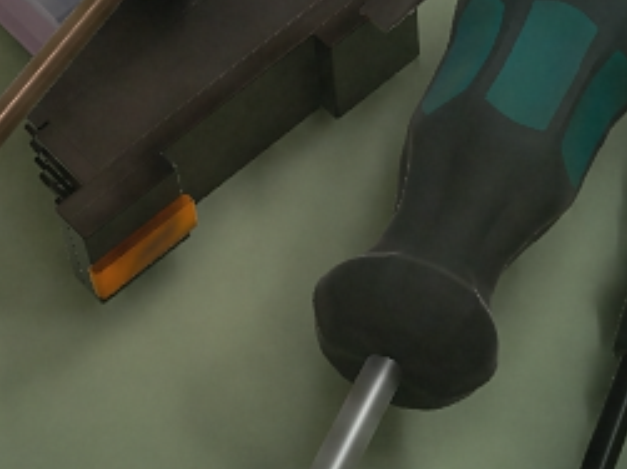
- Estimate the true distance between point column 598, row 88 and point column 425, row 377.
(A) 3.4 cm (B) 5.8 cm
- B
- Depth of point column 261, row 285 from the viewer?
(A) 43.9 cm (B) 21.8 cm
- A
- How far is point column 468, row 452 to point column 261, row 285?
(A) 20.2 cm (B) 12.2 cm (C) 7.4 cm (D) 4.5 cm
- D
